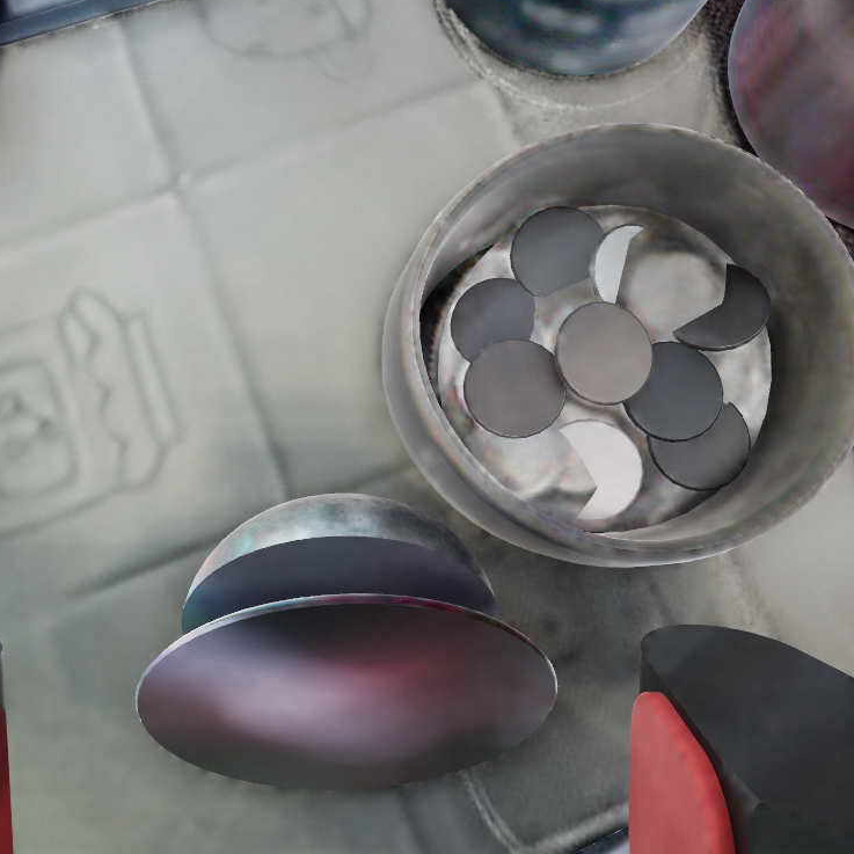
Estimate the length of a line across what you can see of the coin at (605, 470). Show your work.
Actual size ≈ 2.2 cm
Edges: (595, 419), (614, 516)
Size in the image = √((614 - 595)² + (516 - 419)²) = 99 px
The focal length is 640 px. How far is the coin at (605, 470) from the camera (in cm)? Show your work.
Depth = focal length · actual size / size in the image = 640 · 2.2 / 99 = 14.2 cm
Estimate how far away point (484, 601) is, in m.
0.129
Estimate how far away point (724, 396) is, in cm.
14.9
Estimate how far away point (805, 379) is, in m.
0.145
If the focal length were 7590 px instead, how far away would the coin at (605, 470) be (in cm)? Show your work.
Depth = focal length · actual size / size in the image = 7590 · 2.2 / 99 = 168.7 cm
